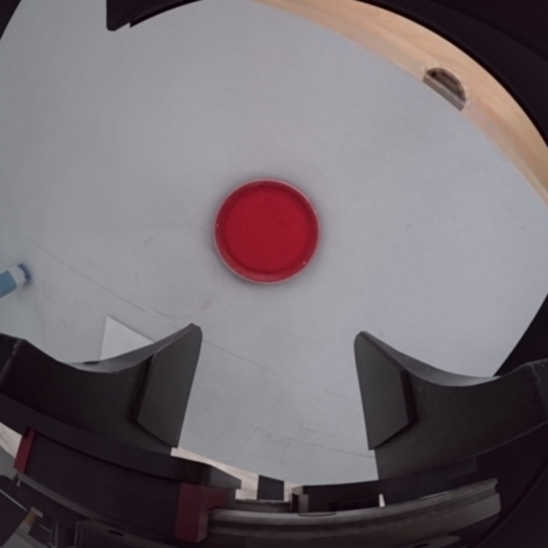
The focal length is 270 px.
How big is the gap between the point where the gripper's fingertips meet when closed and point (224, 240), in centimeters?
9.2

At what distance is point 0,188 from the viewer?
0.203 metres

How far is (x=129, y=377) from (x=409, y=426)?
0.096m

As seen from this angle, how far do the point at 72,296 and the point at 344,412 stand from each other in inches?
12.94

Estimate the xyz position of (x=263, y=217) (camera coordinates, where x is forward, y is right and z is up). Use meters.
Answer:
(0.198, -0.008, 0.041)

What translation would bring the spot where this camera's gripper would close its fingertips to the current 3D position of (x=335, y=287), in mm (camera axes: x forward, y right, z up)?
(85, 50, 17)

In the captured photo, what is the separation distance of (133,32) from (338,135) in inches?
8.29

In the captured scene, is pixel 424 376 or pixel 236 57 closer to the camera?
pixel 424 376

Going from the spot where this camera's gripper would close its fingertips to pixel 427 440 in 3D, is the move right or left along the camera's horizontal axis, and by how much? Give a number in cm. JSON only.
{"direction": "right", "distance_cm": 4.6}

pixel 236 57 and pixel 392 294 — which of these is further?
pixel 392 294

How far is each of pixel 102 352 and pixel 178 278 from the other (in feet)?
0.478

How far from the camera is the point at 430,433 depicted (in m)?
0.064

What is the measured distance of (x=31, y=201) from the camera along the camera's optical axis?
209mm

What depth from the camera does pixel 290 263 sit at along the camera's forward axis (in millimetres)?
209

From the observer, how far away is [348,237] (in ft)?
0.699

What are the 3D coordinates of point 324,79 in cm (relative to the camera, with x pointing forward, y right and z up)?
(17.2, 3.9, 14.9)

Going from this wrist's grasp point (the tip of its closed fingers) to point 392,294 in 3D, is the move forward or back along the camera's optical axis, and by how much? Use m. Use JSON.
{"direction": "forward", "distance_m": 0.085}

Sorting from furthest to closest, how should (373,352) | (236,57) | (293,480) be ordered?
(293,480), (236,57), (373,352)

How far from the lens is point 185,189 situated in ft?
0.673

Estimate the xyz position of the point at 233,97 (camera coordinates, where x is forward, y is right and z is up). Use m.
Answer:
(0.180, -0.031, 0.136)

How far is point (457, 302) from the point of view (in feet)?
0.748

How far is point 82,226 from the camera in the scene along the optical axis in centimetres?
21.7

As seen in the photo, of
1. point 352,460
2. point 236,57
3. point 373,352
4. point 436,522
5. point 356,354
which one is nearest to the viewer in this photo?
point 436,522

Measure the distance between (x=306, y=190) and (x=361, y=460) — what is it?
360 mm

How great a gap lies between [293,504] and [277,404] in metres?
0.207

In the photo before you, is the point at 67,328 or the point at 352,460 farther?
the point at 352,460

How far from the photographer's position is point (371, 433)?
0.106 meters
